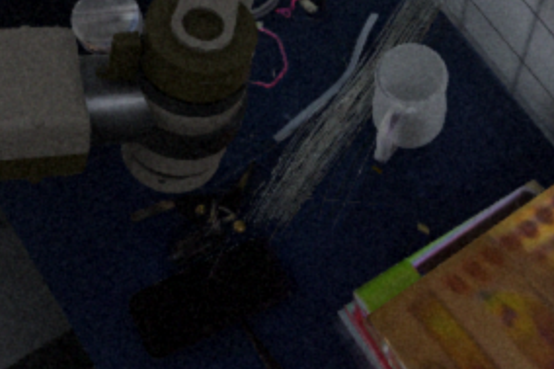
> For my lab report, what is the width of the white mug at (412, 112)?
Roughly 3 in
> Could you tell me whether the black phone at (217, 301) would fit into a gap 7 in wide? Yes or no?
Yes
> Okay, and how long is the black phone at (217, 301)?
Roughly 6 in
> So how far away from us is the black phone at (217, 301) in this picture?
Roughly 44 in
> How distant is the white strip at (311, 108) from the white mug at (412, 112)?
Roughly 6 in
